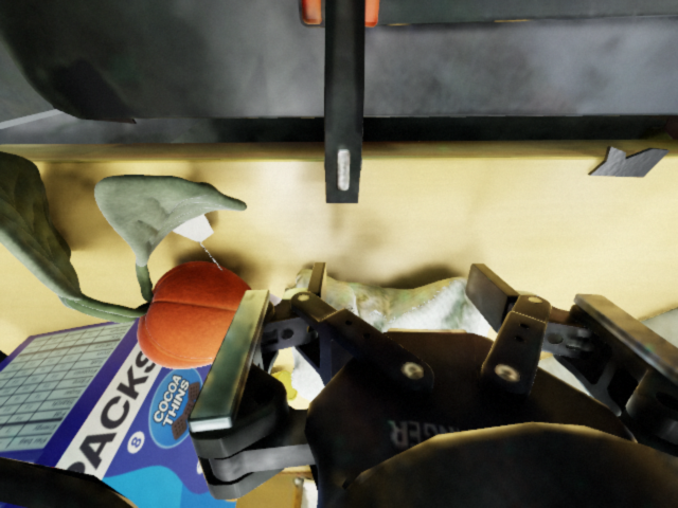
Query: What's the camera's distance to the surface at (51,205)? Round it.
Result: 7 inches
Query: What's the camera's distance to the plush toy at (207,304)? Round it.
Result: 6 inches
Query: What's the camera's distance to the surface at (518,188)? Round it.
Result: 7 inches
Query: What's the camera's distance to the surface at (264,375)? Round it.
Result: 3 inches
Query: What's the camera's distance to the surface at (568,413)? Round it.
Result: 3 inches
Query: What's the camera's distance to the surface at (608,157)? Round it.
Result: 6 inches
